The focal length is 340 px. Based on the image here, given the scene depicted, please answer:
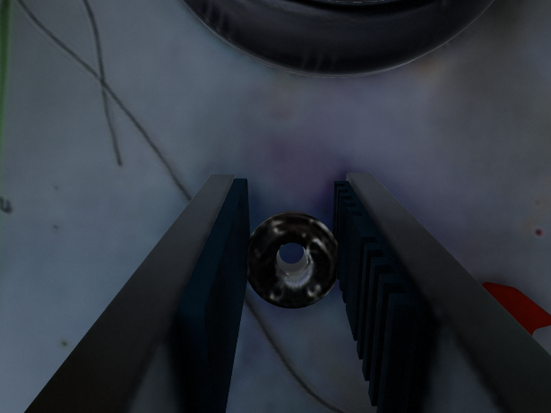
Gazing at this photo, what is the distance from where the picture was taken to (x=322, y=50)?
0.227ft

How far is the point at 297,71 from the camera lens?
7.8 centimetres

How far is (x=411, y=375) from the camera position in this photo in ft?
0.124

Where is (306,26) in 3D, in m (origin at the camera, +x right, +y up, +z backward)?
(0.006, 0.036, -0.065)

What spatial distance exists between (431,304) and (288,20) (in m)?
0.057

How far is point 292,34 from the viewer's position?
6.7cm

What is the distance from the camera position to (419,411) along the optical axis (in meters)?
0.039

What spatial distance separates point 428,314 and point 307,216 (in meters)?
0.043

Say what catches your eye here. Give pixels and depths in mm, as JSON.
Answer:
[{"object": "small metal ring", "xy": [289, 290], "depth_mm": 79}]

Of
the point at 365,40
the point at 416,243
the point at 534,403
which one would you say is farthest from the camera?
the point at 365,40

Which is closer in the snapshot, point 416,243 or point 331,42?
point 416,243

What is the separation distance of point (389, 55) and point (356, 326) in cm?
5.6

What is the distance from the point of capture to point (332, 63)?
0.072 m

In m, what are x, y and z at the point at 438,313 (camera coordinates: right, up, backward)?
(0.016, -0.011, -0.034)

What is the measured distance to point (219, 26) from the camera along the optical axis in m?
0.073

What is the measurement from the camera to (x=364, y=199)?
63 mm

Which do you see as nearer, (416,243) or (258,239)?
(416,243)
